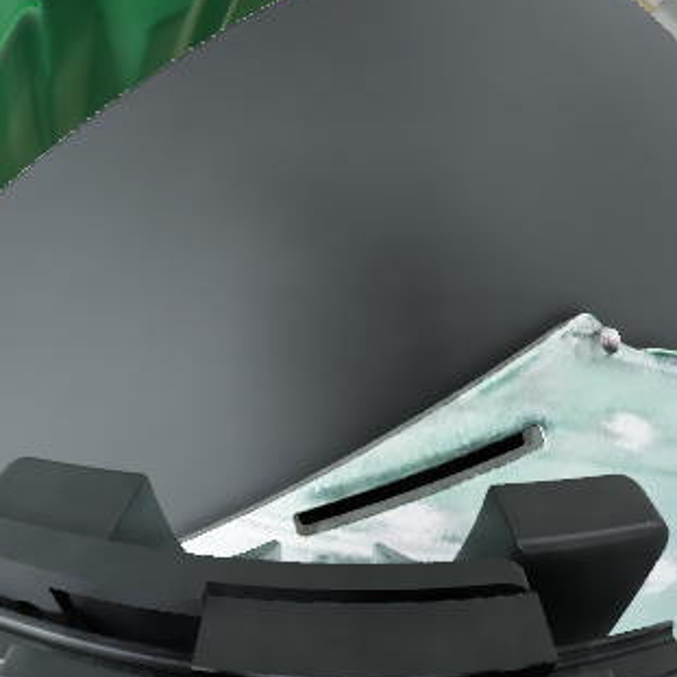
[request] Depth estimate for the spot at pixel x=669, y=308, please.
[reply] 217 millimeters.
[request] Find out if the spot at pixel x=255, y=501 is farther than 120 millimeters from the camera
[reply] Yes.
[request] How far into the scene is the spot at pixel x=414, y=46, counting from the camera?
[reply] 237 millimeters.
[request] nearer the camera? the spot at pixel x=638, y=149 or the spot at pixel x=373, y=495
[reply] The spot at pixel x=373, y=495.
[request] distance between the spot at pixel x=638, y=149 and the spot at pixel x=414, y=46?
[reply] 141 millimeters.
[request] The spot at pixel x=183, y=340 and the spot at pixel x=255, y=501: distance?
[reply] 74 millimeters.
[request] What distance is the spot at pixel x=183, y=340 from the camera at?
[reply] 204 millimeters.
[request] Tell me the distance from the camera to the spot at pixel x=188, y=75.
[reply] 227 millimeters.
